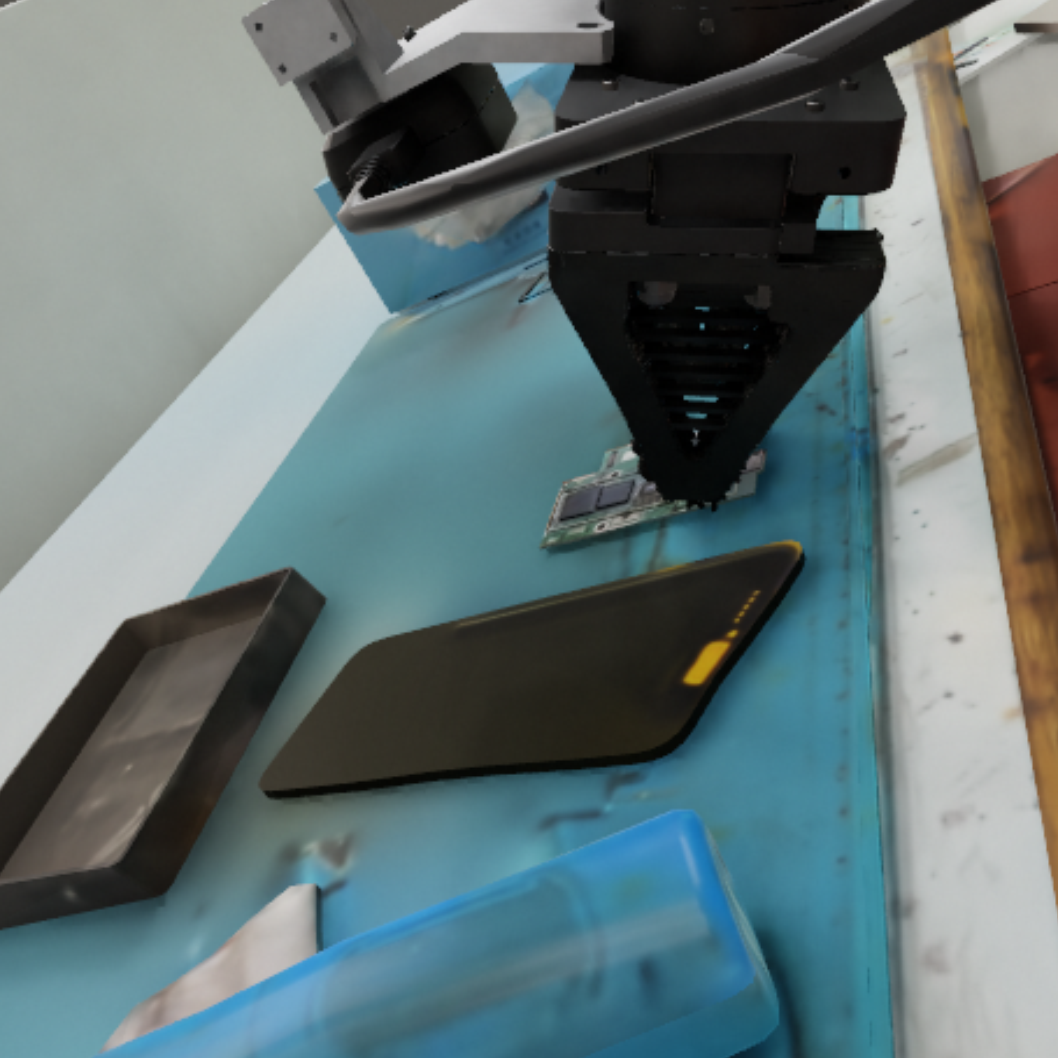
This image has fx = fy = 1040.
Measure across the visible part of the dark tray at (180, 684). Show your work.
Actual size ~ 13.5 cm
Edges: (20, 925), (282, 567)
Size in the image = sqrt((282 - 20)**2 + (925 - 567)**2) = 444 px
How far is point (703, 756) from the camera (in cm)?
21.9
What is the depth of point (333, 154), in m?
0.252
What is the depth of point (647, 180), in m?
0.201
